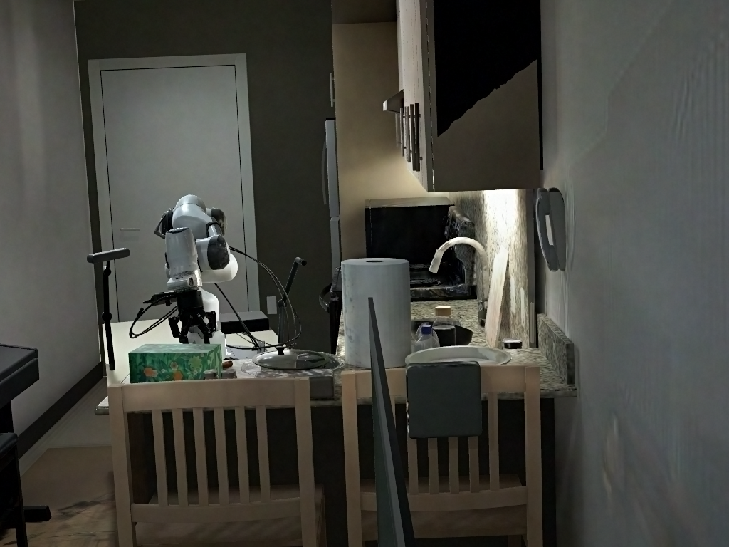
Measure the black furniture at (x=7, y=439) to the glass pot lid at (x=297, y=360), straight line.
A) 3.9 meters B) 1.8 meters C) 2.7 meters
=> B) 1.8 meters
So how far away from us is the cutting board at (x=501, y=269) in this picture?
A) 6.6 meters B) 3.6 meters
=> B) 3.6 meters
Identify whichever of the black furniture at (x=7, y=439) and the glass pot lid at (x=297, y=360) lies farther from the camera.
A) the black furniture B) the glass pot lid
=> A) the black furniture
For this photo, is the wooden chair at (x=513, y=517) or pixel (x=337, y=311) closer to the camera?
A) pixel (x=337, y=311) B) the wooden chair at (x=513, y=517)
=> B) the wooden chair at (x=513, y=517)
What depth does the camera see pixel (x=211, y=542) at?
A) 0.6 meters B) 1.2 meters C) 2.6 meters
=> C) 2.6 meters
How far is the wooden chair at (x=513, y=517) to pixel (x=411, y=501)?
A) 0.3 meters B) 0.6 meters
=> A) 0.3 meters
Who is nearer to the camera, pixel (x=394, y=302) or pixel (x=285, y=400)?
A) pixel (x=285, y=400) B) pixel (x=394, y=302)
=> A) pixel (x=285, y=400)
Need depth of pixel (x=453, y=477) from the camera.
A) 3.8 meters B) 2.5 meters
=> B) 2.5 meters
